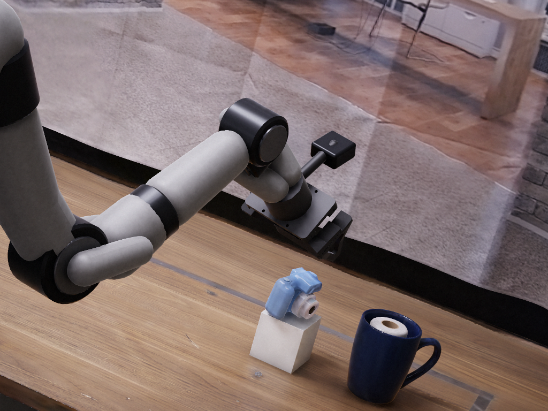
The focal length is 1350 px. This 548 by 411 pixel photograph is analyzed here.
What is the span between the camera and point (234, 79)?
2.162 metres

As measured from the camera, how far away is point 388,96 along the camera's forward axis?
2.069 meters

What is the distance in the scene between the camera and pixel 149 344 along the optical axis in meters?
1.770

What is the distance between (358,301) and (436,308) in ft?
0.460

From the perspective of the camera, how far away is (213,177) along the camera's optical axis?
148.4 centimetres

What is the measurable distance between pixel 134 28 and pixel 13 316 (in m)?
0.636

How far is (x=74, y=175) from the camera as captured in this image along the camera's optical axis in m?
2.279

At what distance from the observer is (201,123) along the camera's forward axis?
7.205 ft

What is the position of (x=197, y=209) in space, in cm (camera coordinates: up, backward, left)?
(-0.4, -148.2, 8.4)

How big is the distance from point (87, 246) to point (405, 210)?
831mm

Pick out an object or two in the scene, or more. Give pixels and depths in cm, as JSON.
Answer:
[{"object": "white block", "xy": [296, 344], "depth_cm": 178.5}, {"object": "dark blue cup", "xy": [381, 371], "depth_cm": 175.2}]

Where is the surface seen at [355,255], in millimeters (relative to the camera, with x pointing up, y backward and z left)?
(-81, -2224, -134)

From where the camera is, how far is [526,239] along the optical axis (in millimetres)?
2052

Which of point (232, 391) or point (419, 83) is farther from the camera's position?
point (419, 83)

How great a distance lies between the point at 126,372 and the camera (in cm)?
168.3

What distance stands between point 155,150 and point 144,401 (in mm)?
696

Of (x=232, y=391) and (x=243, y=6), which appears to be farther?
(x=243, y=6)

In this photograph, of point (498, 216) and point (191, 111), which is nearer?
point (498, 216)
